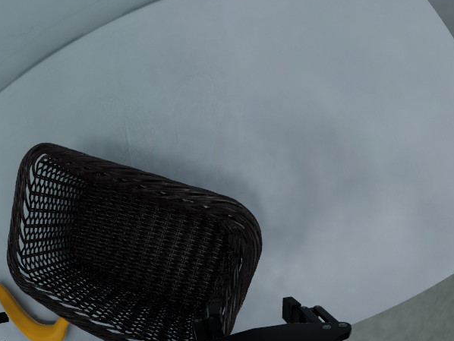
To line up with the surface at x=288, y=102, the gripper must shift right.
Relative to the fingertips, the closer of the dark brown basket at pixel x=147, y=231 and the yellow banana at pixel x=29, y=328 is the dark brown basket.
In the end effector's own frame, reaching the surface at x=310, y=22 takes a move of 14 centimeters right, 37 centimeters up and 11 centimeters forward.
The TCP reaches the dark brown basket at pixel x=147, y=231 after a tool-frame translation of 10 centimeters left, 5 centimeters up and 16 centimeters forward.
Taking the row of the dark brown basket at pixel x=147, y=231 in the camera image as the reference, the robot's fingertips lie below it.
